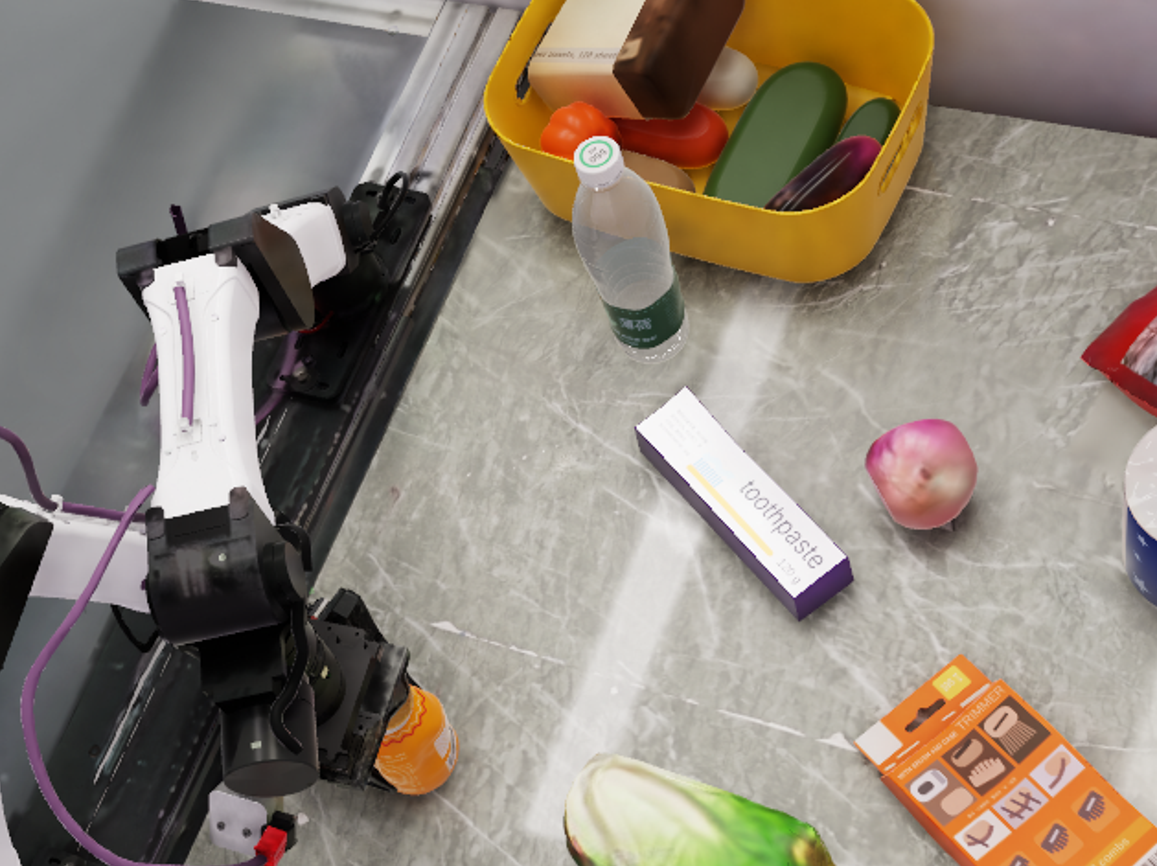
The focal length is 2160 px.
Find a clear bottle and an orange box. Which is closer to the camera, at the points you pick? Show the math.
Clear bottle: pixel (648, 307), depth ≈ 157.6 cm
Orange box: pixel (1093, 844), depth ≈ 138.0 cm
Depths: 138.0 < 157.6
Closer to the camera: orange box
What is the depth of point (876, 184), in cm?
155.1
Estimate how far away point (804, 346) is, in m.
1.62
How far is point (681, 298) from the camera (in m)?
1.62
